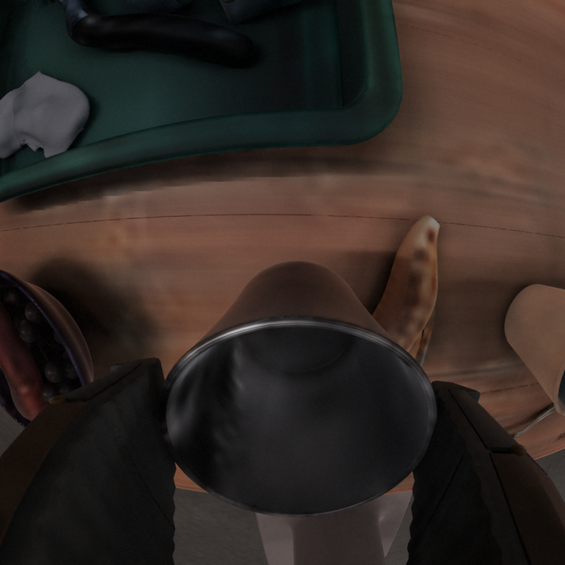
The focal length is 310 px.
L/R of the crumpled cloth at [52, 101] w.r.t. gripper	Left.
approach-axis distance from the gripper tips to the crumpled cloth	0.104 metres.
the half peeled toy banana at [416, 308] along-axis offset from the gripper tips	0.090 metres.
the long handled dish brush forward separation from fingertips along the gripper's axis	0.099 metres.
L/R of the long handled dish brush w.r.t. gripper	Left.
